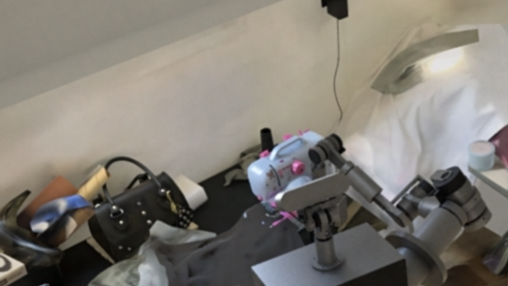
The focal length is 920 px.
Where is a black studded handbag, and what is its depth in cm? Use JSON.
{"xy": [123, 217], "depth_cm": 265.6}
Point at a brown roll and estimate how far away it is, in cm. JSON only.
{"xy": [58, 235], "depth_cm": 253.5}
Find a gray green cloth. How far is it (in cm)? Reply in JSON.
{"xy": [116, 276], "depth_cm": 260.7}
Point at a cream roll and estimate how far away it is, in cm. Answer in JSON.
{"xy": [91, 185], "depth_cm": 263.9}
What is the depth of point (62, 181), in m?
2.623
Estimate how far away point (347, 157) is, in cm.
313.4
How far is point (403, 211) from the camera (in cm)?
247.0
